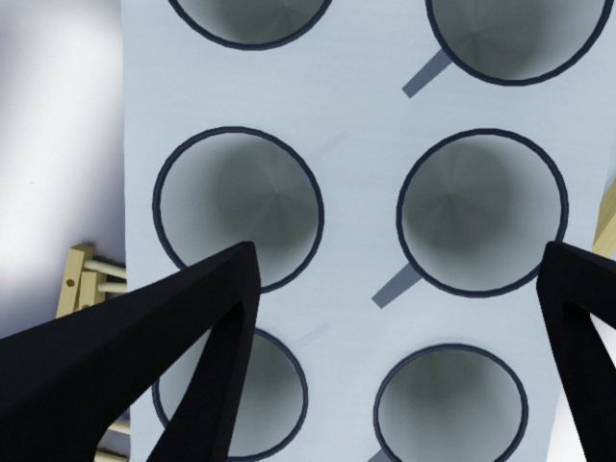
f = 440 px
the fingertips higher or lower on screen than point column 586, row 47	lower
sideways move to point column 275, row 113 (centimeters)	left by 3.5
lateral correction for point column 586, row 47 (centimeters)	right by 5.3
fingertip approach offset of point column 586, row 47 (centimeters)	4.4
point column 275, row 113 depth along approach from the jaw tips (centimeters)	4.2
